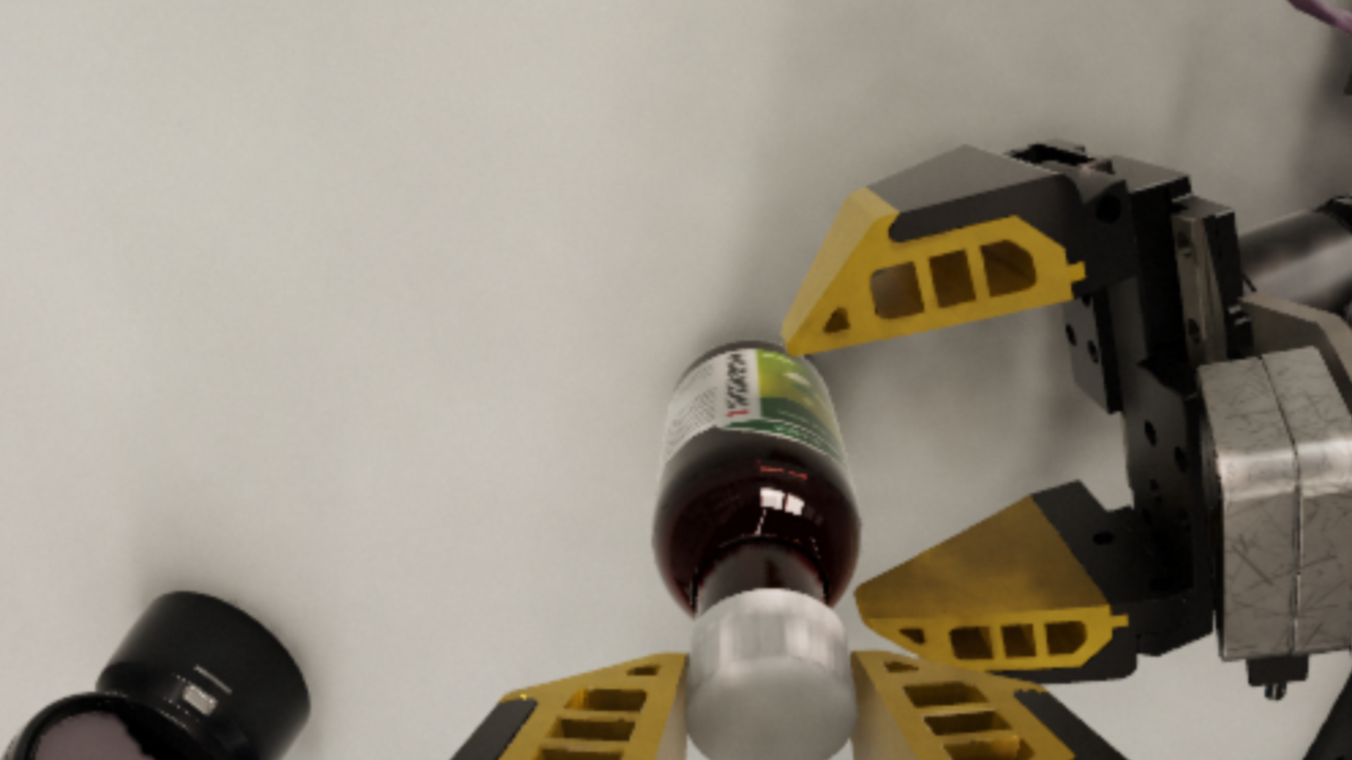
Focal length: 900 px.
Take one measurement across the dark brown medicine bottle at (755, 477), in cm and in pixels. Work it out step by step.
Actual size ≈ 4.4 cm
Opposite edges: (657, 487), (850, 468)
Size in the image = √((850 - 657)² + (487 - 468)²) = 194 px
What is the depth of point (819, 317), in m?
0.19
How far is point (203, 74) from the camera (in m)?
0.24
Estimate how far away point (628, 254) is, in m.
0.26
